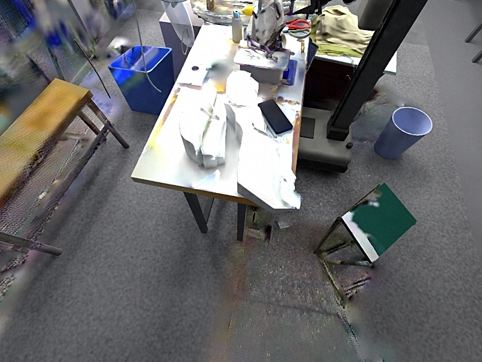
Q1. Which is the far one, the blue bucket at x=404, y=119 or the overlock sewing machine at x=269, y=22?
A1. The blue bucket is deeper.

Q2. How wide must the gripper open to fit around the blue bucket at x=404, y=119? I need it in centimetres.
A2. 25.8 centimetres or so.

Q3. Which is the closer of the two, the stool at x=374, y=235 or the translucent curved sheet at x=179, y=15?
A3. The translucent curved sheet is the nearer one.

Q4. Quick one: depth of the sewing machine bed at x=241, y=58? I need it in centimetres.
A4. Looks like 85.0 centimetres.

